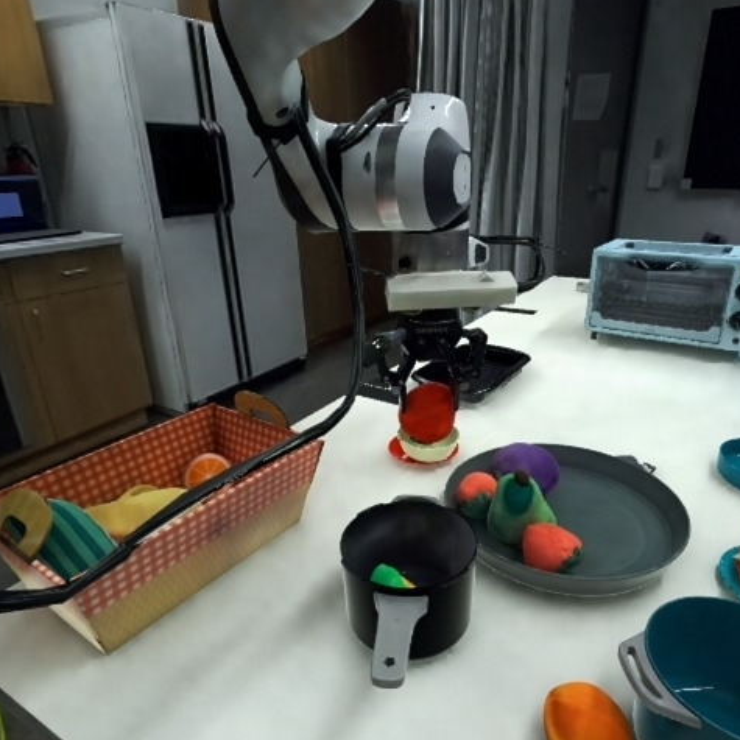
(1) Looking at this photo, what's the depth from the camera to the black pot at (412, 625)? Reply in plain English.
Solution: 367 millimeters or so.
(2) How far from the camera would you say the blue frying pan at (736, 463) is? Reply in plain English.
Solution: The depth is 670 millimeters.
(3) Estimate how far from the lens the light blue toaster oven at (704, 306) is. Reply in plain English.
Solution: Close to 1019 millimeters.
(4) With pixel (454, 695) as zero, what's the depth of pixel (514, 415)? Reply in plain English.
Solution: 453 millimeters, approximately.
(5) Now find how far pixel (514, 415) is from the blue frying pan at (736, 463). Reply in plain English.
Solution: roughly 305 millimeters
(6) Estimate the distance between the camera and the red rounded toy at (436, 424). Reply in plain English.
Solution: Close to 671 millimeters.
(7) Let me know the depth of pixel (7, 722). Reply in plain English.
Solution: It's 1235 millimeters away.
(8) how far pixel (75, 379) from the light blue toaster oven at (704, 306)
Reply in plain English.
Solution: Approximately 2200 millimeters.
